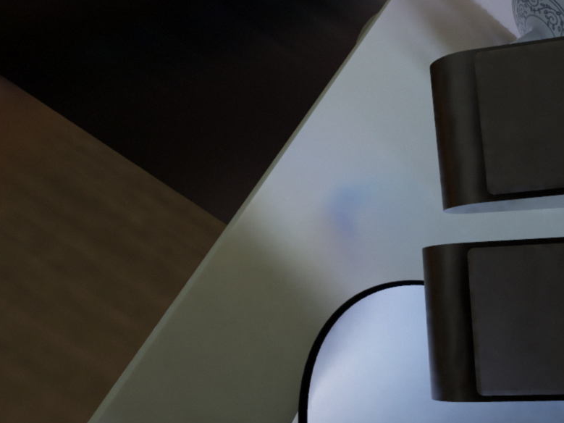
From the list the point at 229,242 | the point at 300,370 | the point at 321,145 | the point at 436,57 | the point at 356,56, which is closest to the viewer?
the point at 300,370

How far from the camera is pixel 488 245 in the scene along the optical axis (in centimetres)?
13.4

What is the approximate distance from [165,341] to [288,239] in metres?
0.074

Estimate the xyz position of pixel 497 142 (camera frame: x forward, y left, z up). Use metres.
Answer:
(0.131, -0.038, 0.012)

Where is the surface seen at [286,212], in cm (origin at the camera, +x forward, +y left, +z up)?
(28.8, -0.2, 0.0)

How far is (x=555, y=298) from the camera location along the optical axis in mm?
128

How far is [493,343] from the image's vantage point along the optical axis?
129 millimetres

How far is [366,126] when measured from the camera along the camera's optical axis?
14.37 inches

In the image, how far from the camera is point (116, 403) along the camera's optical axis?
0.198 metres

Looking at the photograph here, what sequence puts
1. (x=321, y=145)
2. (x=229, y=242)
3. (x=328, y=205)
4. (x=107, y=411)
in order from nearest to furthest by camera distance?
(x=107, y=411) < (x=229, y=242) < (x=328, y=205) < (x=321, y=145)

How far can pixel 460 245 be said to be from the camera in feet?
0.444

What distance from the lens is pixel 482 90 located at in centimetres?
13.2

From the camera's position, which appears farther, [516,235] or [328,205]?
[516,235]

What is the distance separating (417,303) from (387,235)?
11.3 centimetres

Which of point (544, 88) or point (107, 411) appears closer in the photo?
point (544, 88)

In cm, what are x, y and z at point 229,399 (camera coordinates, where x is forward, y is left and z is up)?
(21.6, 1.5, -5.5)

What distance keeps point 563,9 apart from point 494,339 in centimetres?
41.5

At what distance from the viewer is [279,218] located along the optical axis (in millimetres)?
284

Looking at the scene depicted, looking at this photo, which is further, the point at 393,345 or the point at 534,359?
the point at 393,345

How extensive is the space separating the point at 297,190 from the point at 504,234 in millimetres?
119

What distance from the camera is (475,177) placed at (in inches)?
5.25

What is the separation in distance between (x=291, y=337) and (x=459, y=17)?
37.4 centimetres

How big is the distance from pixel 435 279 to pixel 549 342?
0.023 m
